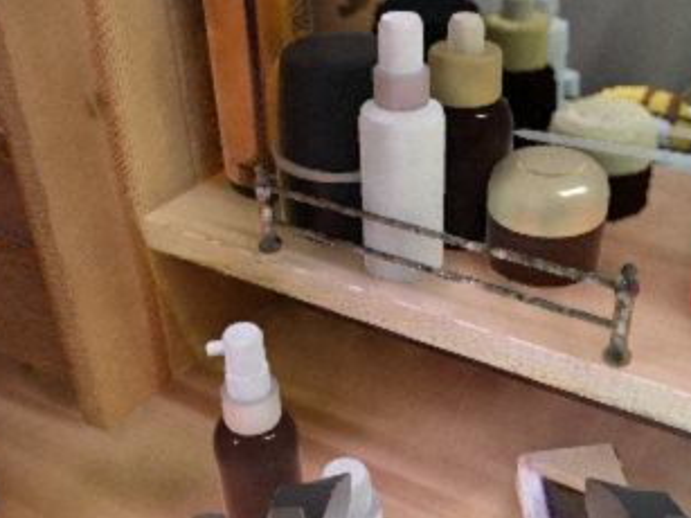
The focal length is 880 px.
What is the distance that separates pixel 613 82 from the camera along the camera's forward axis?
36.3cm

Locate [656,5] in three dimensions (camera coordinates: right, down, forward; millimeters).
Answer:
(121, -98, 339)

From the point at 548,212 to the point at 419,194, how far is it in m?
0.051

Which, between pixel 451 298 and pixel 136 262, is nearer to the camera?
pixel 451 298

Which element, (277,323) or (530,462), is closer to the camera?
(530,462)

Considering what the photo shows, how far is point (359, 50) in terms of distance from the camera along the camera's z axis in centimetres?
38.1

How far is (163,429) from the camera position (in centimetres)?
45.4

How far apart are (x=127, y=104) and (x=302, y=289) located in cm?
11.7

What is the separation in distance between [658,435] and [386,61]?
234mm

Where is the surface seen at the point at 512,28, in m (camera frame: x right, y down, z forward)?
(0.071, -0.099, 0.378)

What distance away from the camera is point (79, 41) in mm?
380

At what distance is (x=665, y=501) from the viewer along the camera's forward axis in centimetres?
18.4

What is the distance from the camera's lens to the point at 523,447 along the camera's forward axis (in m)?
0.427

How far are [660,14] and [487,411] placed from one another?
212 mm

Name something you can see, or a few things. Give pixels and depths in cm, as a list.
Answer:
- white cosmetic bottle (415, 145): 34.0 cm
- thin metal rail (622, 307): 30.8 cm

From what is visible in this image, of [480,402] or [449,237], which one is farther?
[480,402]

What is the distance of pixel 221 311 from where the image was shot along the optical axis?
50.8cm

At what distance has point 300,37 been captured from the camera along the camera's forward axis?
1.345ft
